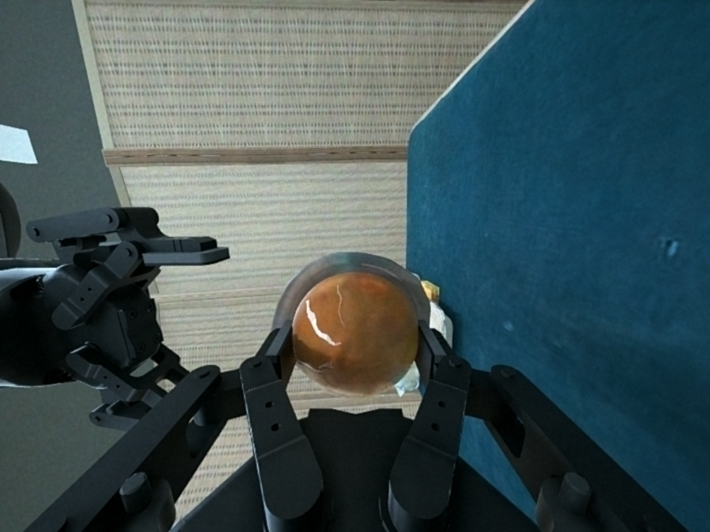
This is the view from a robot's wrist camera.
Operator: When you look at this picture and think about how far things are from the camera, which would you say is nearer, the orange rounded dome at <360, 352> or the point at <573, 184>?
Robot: the orange rounded dome at <360, 352>
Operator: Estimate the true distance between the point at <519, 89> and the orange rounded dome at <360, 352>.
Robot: 334 millimeters
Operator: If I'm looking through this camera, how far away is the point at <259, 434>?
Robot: 66 millimeters
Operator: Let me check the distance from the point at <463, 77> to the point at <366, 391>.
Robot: 472 millimeters
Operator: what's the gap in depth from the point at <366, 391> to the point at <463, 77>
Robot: 262 millimeters
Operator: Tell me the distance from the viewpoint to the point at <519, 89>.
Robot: 272 millimeters
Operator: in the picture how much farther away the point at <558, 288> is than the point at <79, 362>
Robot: 89 millimeters
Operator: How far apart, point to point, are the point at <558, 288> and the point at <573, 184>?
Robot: 94 millimeters
